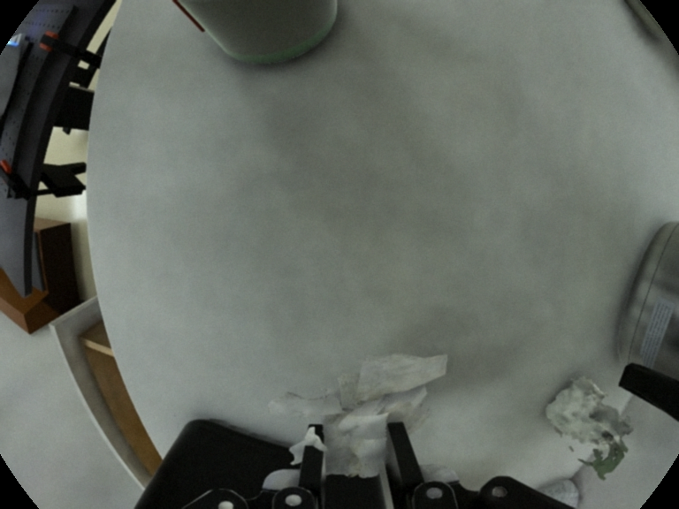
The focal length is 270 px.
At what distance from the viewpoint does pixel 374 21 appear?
0.10 m

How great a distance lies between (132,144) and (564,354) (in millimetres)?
337

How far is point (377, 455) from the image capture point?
84 mm

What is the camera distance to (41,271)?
0.76 metres

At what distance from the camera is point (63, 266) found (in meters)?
0.91

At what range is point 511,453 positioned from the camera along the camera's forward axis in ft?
0.61

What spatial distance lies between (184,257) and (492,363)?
0.668ft

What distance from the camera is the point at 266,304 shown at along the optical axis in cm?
14.1

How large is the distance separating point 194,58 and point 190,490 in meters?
0.25

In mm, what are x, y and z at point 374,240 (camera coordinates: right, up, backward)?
(17, 7, -132)

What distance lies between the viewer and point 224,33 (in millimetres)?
76

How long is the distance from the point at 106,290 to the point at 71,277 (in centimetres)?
155.6

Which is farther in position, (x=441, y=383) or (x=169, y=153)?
(x=441, y=383)

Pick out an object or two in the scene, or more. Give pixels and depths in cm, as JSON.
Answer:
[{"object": "white scraps", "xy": [368, 391], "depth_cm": 9.3}]

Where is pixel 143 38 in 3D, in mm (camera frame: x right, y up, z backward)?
(-124, 137, -100)

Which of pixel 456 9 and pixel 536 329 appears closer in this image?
pixel 456 9

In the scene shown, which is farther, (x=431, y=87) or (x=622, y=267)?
(x=622, y=267)

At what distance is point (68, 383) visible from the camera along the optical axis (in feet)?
1.77
